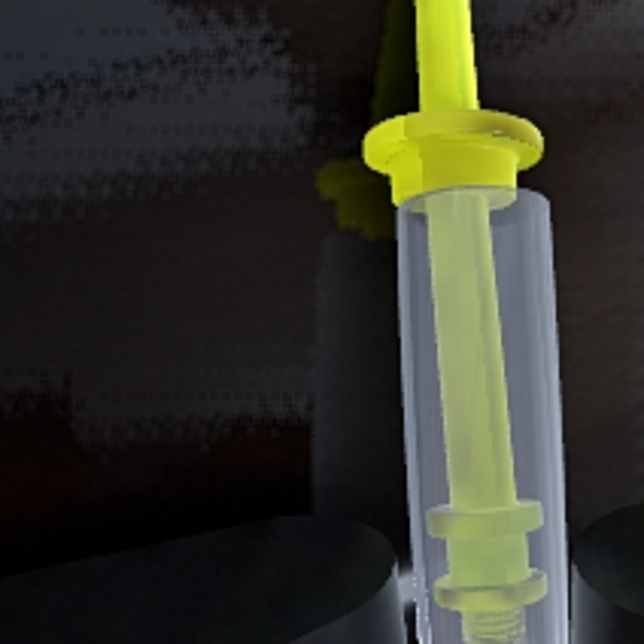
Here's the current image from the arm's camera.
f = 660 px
Query: Check whether the distance from the camera to the yellow rod at x=451, y=83 is below 3 cm. Write 1 for yes and 0 for no.
Result: 0
Query: From where this photo was taken, how far away is pixel x=144, y=332? No need to be exact.
Result: approx. 8 cm
Query: Pixel x=50, y=244 is how far from the camera? No need to be exact.
Result: approx. 8 cm
Query: how far is pixel x=302, y=101 from pixel x=144, y=332 in real life
No need to be exact.
Result: approx. 4 cm
Query: Next, the distance between the yellow rod at x=451, y=83 and pixel x=159, y=126. No need to be exact.
Result: approx. 4 cm
Query: Pixel x=302, y=101 — depth? No need to be exact.
Result: approx. 9 cm
